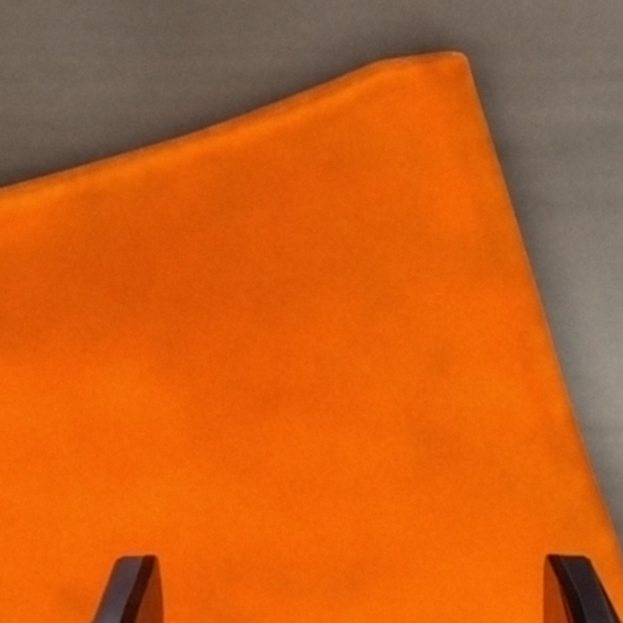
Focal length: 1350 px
Prompt: Tell me if the surface at (565, 496) is beyond 13 cm from the camera. Yes or no?
Response: yes

Prompt: The surface at (579, 275) is how far from the camera in cm? No need to be exact.
Response: Looks like 25 cm.

Prompt: What's the camera's distance to the surface at (210, 557) in cm? No need to be exact.
Response: 25 cm from the camera.

